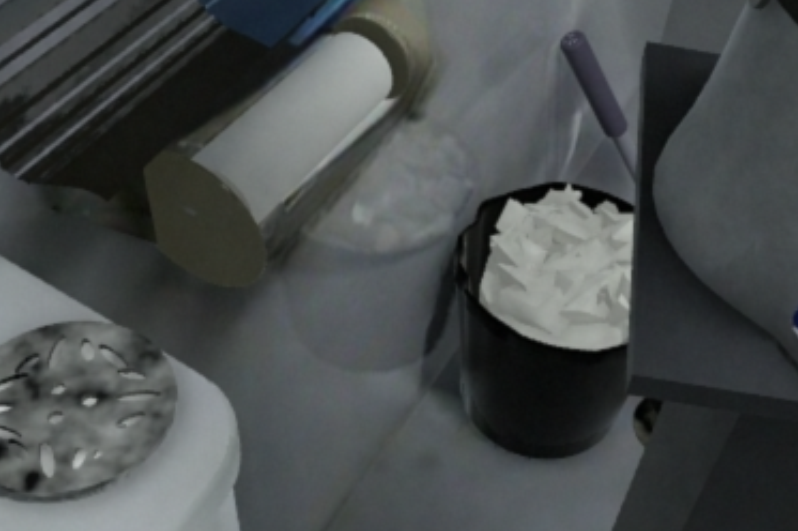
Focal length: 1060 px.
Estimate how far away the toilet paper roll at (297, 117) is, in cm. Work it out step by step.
True size ≈ 5.0 cm
Edges: (270, 90), (331, 150)
Size in the image = √((331 − 270)² + (150 − 90)²) = 86 px
Depth = focal length × true size / size in the image = 1060 × 5.0 / 86 = 61.6 cm
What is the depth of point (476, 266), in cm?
128.7
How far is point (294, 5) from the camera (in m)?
0.527
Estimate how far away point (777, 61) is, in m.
0.351
